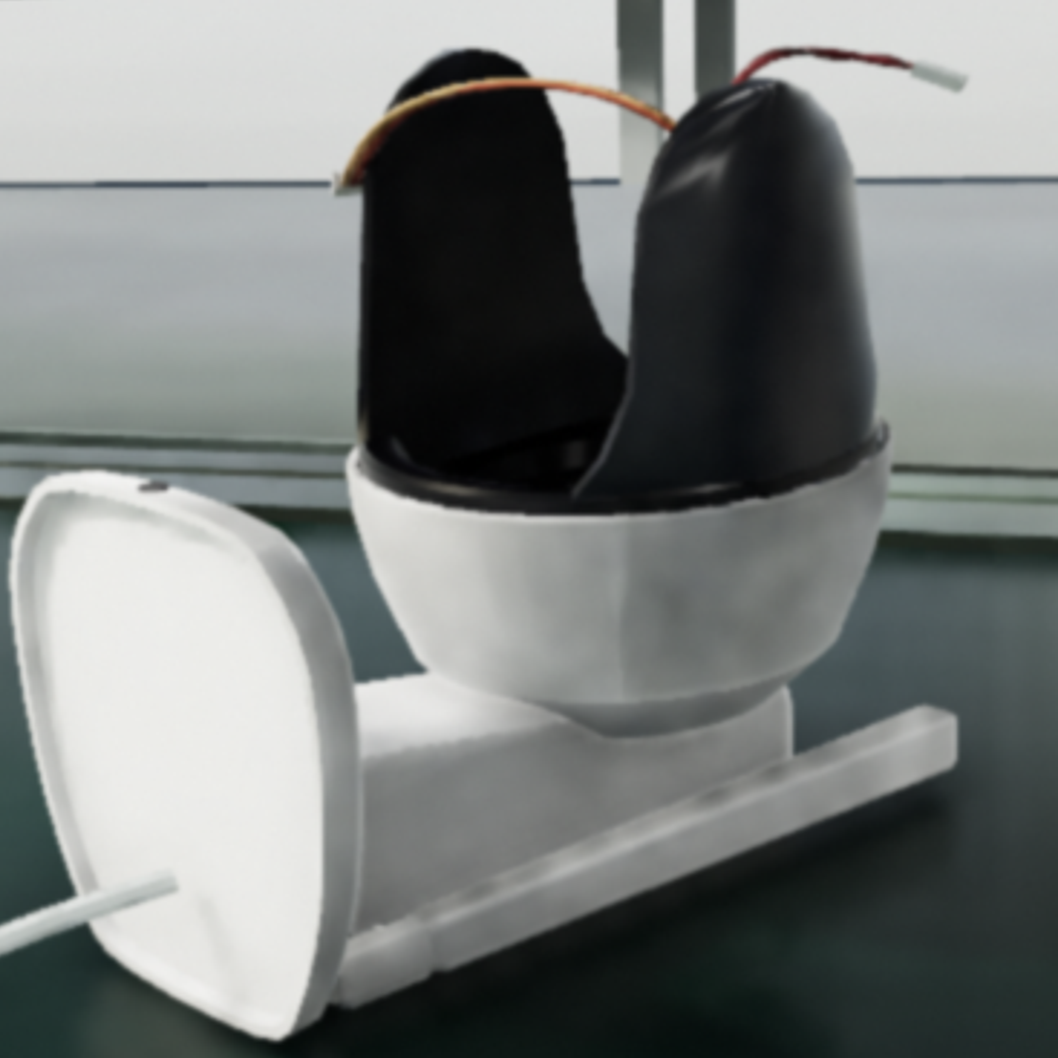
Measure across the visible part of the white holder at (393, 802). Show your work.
Physical span ~ 12.4 cm
Opposite edges: (40, 770), (789, 695)
Apparent span = sqrt((789 - 40)**2 + (770 - 695)**2) = 753 px
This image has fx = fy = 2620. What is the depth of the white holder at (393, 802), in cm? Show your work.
Distance = focal length * physical span / apparent span = 2620 * 12.4 / 753 = 43.1 cm
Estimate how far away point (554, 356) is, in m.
0.47
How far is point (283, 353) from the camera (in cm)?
80.1
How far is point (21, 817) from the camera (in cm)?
48.9
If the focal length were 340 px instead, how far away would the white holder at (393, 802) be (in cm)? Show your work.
Distance = focal length * physical span / apparent span = 340 * 12.4 / 753 = 5.6 cm
